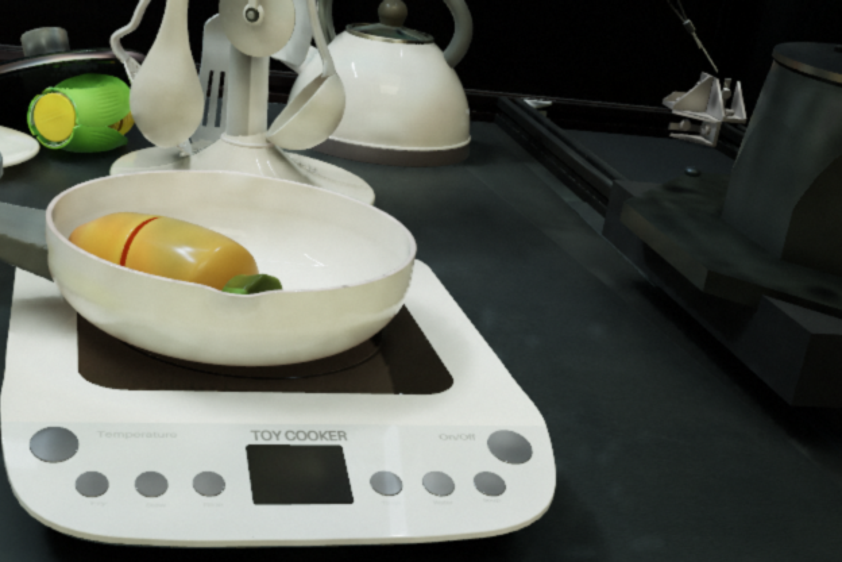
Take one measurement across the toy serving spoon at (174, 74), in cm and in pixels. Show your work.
Physical span ≈ 3.0 cm
Endpoints: (136, 74), (196, 74)
Span in the image = 196 - 136 = 60 px
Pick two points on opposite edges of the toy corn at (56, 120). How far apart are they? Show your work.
Physical span ≈ 2.5 cm
Endpoints: (47, 94), (63, 140)
Span in the image = sqrt((63 - 47)^2 + (140 - 94)^2) = 49 px
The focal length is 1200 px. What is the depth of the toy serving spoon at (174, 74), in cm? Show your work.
Distance = focal length * physical span / span in the image = 1200 * 3.0 / 60 = 60.0 cm
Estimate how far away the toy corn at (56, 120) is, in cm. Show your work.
Distance = focal length * physical span / span in the image = 1200 * 2.5 / 49 = 61.2 cm
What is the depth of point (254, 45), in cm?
57.7
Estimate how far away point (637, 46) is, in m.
0.92
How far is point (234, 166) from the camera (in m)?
0.60
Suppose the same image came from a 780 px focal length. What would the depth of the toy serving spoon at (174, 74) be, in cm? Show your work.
Distance = focal length * physical span / span in the image = 780 * 3.0 / 60 = 39.0 cm
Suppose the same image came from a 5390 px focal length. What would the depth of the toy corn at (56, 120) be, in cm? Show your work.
Distance = focal length * physical span / span in the image = 5390 * 2.5 / 49 = 275.0 cm
